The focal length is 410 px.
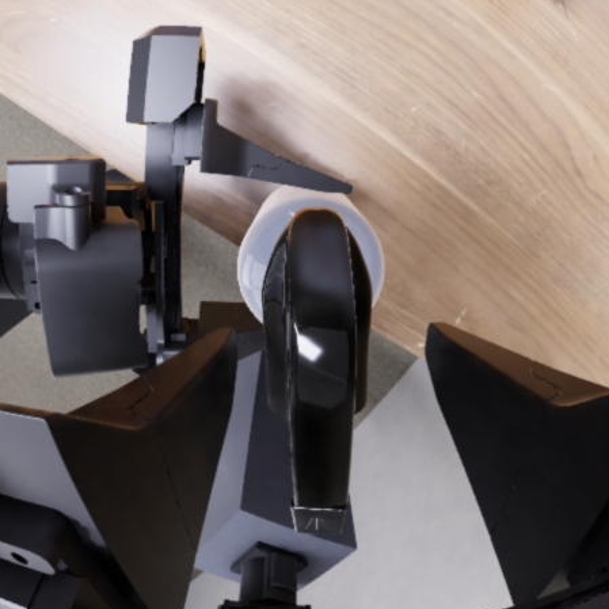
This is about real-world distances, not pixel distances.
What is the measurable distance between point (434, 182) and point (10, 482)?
262 millimetres

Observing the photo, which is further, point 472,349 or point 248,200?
point 248,200

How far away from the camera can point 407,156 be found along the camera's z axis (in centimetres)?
24.2

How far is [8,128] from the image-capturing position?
979mm

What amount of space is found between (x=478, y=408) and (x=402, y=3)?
9.55 inches

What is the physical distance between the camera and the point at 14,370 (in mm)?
1317

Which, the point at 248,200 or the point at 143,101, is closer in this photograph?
the point at 143,101

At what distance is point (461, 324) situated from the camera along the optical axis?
0.946ft

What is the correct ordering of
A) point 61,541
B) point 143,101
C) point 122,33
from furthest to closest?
1. point 122,33
2. point 143,101
3. point 61,541

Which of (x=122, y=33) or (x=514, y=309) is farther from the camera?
(x=514, y=309)

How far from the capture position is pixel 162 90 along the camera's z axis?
128 mm

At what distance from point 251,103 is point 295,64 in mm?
36

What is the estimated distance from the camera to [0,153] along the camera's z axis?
1.009 meters

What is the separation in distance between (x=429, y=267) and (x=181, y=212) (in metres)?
0.171

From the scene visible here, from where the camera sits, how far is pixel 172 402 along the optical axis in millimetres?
64

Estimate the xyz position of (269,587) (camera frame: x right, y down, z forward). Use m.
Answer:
(-0.033, 0.278, 0.337)

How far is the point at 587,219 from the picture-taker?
25.9 centimetres

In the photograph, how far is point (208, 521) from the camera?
0.424m

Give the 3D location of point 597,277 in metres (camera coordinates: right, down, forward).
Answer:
(0.239, -0.015, 0.278)

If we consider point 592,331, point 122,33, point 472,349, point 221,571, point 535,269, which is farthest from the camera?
point 221,571

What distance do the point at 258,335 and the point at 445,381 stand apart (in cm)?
11.4

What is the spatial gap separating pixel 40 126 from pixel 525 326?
1.317 meters

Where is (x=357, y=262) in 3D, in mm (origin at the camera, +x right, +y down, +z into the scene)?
(13, -11, 103)
